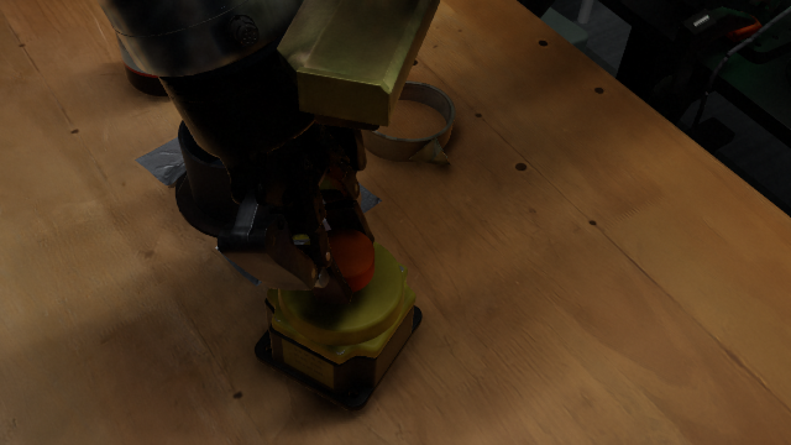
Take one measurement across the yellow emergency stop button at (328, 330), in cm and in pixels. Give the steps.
Physical size ≈ 10.4 cm
Opposite edges: (295, 380), (384, 247)
Apparent size = sqrt((384 - 295)^2 + (380 - 247)^2) = 160 px
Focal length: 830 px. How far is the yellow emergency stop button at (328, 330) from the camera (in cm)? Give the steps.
Depth = focal length * physical size / apparent size = 830 * 10.4 / 160 = 54.0 cm
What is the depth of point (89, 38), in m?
0.774
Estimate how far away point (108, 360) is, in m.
0.552
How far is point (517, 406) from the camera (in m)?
0.546
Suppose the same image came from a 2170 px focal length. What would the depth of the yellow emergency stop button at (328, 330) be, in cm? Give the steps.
Depth = focal length * physical size / apparent size = 2170 * 10.4 / 160 = 141.1 cm
